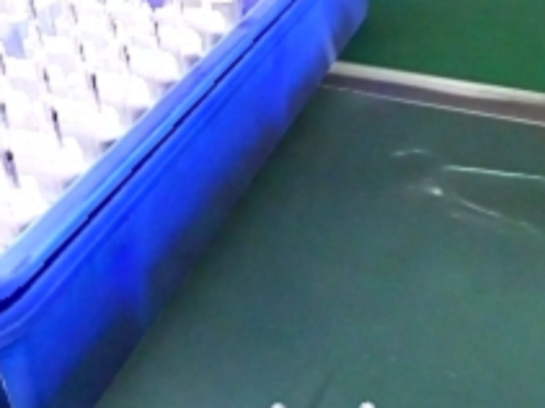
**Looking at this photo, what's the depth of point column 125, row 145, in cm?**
24.8 cm.

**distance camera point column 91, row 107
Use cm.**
27.2 cm.

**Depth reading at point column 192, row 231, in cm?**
31.7 cm.

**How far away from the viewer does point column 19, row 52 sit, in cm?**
41.4 cm.

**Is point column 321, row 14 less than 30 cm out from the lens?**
No.

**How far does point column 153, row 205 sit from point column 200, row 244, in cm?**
5.7 cm.

